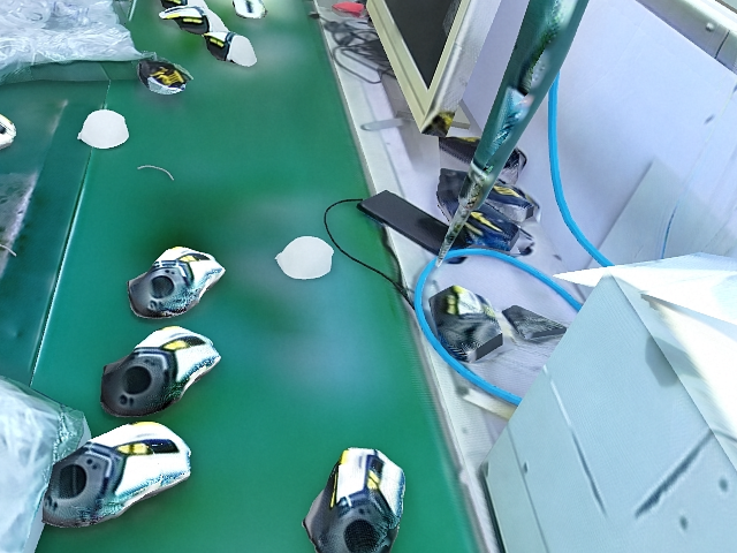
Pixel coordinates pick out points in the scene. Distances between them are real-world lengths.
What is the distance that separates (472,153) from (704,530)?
788 mm

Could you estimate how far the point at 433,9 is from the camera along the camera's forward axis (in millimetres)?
1054

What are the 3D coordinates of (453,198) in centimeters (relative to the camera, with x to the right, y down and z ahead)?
(12.5, -11.5, 98.5)

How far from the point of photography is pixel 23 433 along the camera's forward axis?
0.526 m

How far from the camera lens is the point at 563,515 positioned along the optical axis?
50.6cm

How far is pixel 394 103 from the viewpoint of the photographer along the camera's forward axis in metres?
1.254

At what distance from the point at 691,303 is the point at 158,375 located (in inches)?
17.29

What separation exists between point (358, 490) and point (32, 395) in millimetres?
284

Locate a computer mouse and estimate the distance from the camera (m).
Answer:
(159, 377), 0.598 m

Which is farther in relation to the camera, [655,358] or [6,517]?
[6,517]

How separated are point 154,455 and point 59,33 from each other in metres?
0.794

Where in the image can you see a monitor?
(427, 73)

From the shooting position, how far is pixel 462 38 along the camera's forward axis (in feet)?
3.142

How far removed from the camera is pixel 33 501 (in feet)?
1.627

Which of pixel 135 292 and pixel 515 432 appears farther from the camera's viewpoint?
pixel 135 292

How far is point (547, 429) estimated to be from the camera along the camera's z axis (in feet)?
1.785

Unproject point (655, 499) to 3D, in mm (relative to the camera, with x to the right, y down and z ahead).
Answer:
(179, 139, 416)

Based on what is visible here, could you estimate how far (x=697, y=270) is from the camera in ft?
1.748

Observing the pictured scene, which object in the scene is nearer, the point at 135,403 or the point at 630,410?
the point at 630,410

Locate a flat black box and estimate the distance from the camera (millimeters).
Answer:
(407, 222), 949 millimeters
